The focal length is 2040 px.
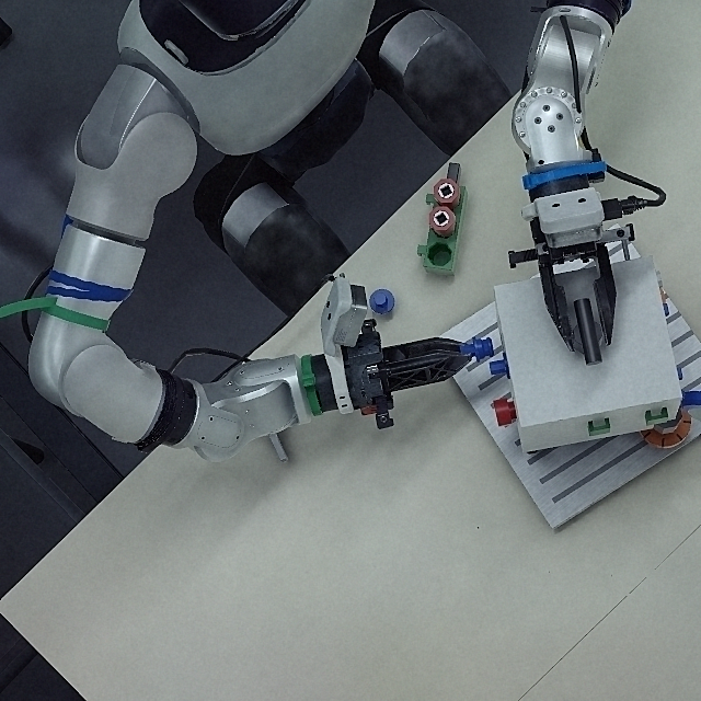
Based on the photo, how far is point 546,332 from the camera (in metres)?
1.659

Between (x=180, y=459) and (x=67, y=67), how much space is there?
1054 millimetres

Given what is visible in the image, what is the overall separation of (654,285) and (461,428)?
25.5cm

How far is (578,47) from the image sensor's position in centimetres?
162.1

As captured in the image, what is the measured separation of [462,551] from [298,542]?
0.148 metres

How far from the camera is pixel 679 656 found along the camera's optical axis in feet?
5.785

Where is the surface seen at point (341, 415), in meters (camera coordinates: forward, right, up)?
(1.845, -0.008, -0.059)

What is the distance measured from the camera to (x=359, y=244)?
2663mm

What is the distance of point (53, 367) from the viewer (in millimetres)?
1614

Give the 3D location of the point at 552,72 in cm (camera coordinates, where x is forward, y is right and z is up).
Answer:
(162.3, 16.1, 22.1)

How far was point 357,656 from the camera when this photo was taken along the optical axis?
5.922ft

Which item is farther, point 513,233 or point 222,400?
point 513,233

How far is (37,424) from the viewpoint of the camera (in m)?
2.548

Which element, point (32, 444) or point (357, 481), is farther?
point (32, 444)

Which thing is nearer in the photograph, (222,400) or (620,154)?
(222,400)

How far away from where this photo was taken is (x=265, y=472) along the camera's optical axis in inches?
72.69

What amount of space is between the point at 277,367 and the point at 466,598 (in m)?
0.270
